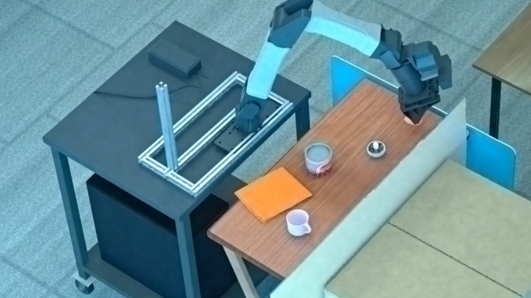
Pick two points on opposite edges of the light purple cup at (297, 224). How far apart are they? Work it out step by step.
Physical size ≈ 6.3 cm
Edge pixels: (295, 209), (300, 235)
Size in the image = √((300 − 295)² + (235 − 209)²) = 26 px
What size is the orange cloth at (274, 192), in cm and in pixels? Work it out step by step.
Physical size ≈ 14.4 cm
Edge pixels: (248, 208), (297, 180)
Size in the image = √((297 − 248)² + (208 − 180)²) = 56 px
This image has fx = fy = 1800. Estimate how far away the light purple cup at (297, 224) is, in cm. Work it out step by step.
Distance from the camera = focal length × physical size / size in the image = 1800 × 6.3 / 26 = 436.2 cm
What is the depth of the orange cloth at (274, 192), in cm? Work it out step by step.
Distance from the camera = focal length × physical size / size in the image = 1800 × 14.4 / 56 = 462.9 cm
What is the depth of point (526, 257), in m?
4.162
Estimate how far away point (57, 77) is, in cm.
569.8
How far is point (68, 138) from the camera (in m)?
4.602
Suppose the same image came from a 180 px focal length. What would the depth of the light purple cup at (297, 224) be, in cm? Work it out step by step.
Distance from the camera = focal length × physical size / size in the image = 180 × 6.3 / 26 = 43.6 cm
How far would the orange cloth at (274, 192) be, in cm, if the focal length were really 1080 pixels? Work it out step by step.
Distance from the camera = focal length × physical size / size in the image = 1080 × 14.4 / 56 = 277.7 cm
